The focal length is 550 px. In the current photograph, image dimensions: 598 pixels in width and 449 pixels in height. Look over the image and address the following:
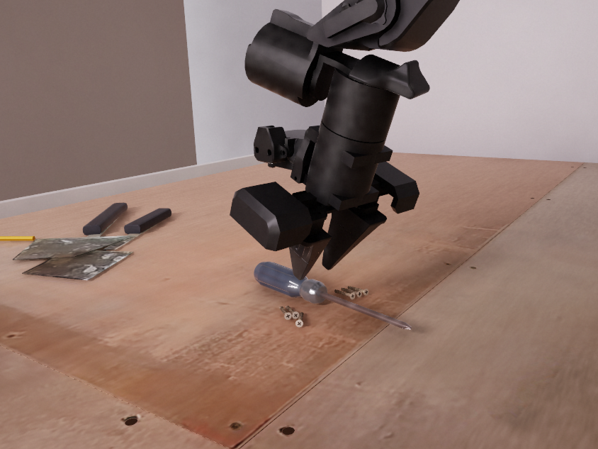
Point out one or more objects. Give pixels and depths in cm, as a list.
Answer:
- scraper (83, 263): 70.5 cm
- blue handled screwdriver (317, 293): 53.4 cm

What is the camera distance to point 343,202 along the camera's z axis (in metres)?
0.454

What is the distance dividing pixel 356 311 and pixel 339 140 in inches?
6.44

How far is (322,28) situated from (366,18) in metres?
0.039

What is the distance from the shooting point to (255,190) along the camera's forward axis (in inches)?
17.47

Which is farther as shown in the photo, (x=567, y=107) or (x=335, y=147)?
(x=567, y=107)

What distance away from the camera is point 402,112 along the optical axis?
1.602m

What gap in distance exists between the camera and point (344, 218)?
521mm

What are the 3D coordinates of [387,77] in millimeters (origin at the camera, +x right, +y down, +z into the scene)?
(67, -111, 404)

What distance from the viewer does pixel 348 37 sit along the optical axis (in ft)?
1.298

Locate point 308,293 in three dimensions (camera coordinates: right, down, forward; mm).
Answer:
(10, 67, 536)

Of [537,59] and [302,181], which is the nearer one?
[302,181]

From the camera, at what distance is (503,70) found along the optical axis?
1.402m

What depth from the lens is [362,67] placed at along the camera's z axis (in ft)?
1.350

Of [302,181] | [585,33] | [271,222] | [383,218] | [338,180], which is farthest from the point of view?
[585,33]

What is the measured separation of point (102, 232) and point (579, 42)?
1.167m

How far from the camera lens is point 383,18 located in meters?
0.377

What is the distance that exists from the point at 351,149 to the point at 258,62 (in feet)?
0.349
